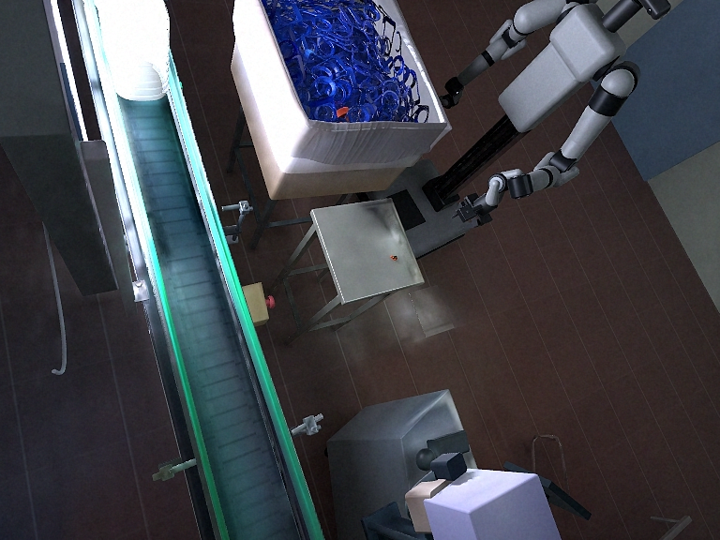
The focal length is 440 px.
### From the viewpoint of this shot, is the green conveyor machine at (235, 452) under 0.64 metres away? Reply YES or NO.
NO

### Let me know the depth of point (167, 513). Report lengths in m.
roughly 1.55 metres

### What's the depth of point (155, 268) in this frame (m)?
roughly 0.92 metres

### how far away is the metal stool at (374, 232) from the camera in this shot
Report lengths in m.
roughly 1.40 metres

